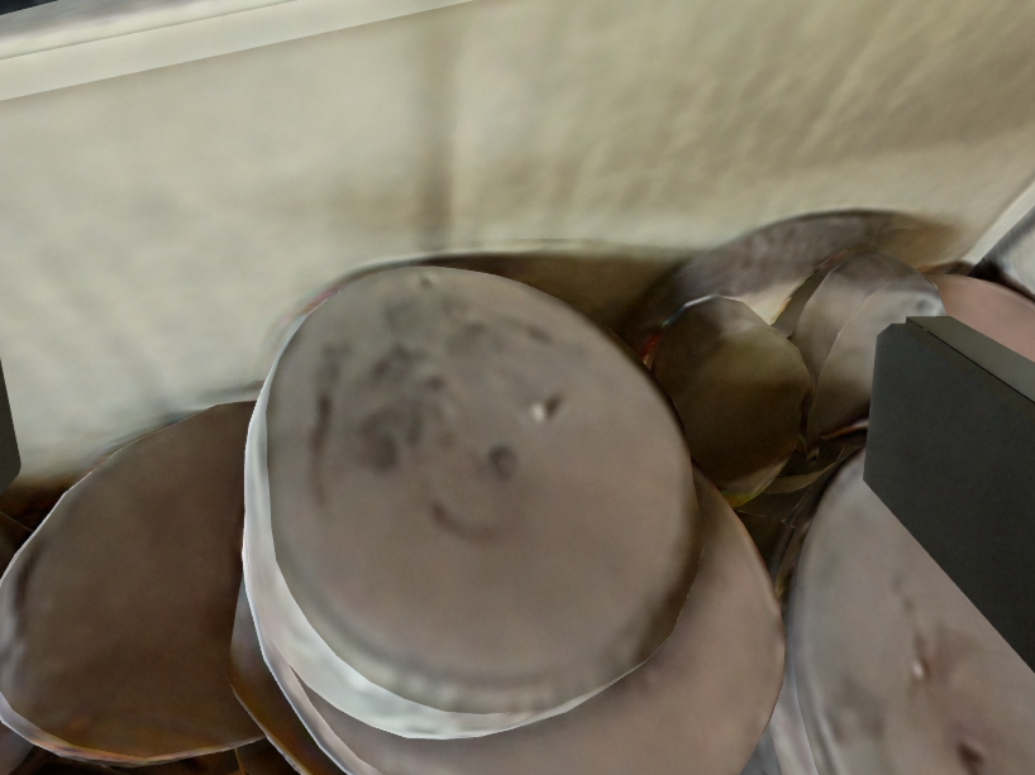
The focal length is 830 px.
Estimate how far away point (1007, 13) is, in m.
0.129
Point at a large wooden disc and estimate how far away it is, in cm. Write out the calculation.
Position in the image: (483, 534)
Edge pixels: (456, 269), (487, 734)
Span in the image = sqrt((487 - 456)**2 + (734 - 269)**2) = 466 px
Real span ~ 6.3 cm
Distance = focal length * real span / span in the image = 830 * 6.3 / 466 = 11.2 cm
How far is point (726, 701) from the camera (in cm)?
11.5
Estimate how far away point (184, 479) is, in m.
0.133
